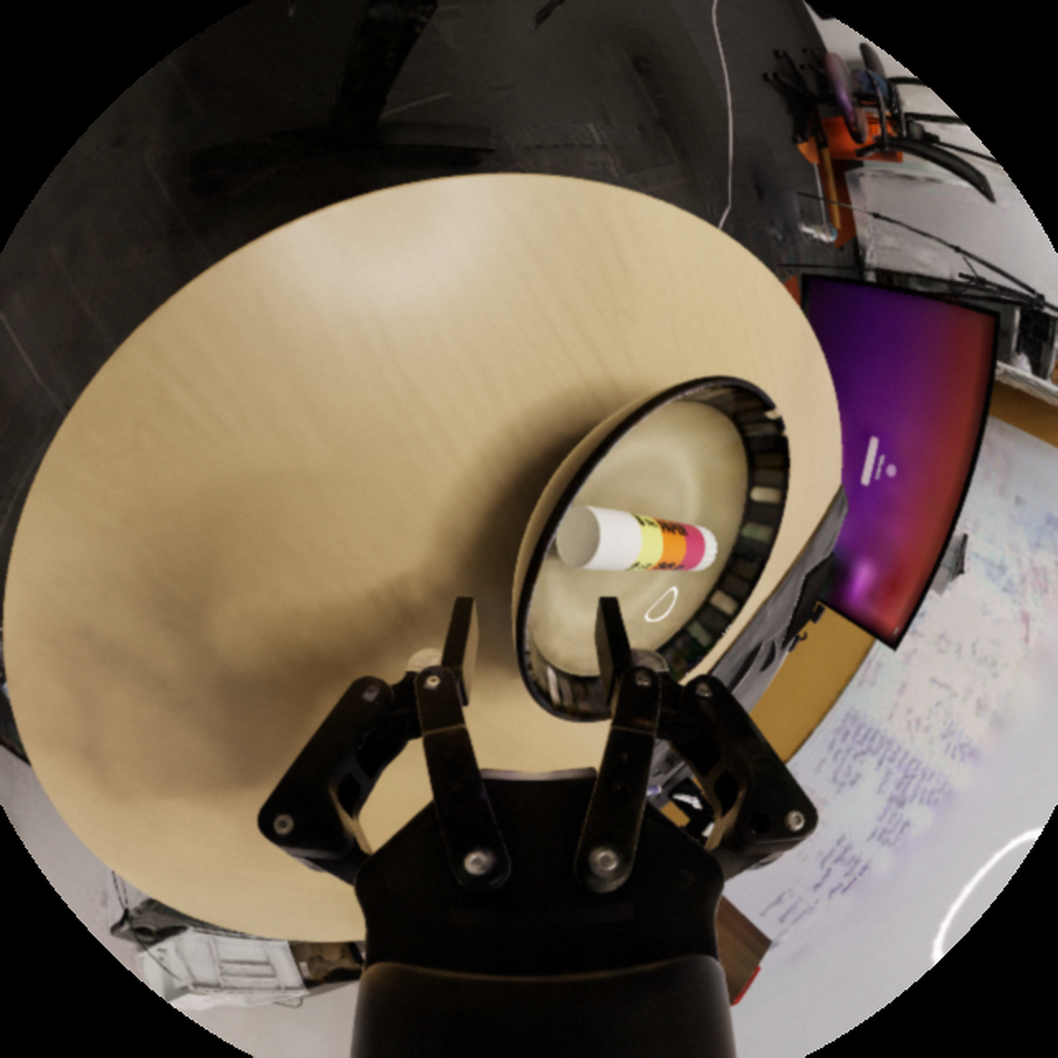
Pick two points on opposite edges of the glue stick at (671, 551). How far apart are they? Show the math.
Physical size ≈ 2.6 cm
Edge pixels: (669, 570), (675, 522)
Size in pixels = √((675 - 669)² + (570 - 522)²) = 48 px
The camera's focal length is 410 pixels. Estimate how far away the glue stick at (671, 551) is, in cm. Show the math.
Distance from the camera = focal length × physical size / size in pixels = 410 × 2.6 / 48 = 22.2 cm
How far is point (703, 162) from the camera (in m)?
0.885
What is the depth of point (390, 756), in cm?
11.1
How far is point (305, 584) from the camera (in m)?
0.158
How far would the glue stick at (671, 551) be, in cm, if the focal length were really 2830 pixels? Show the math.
Distance from the camera = focal length × physical size / size in pixels = 2830 × 2.6 / 48 = 153.3 cm
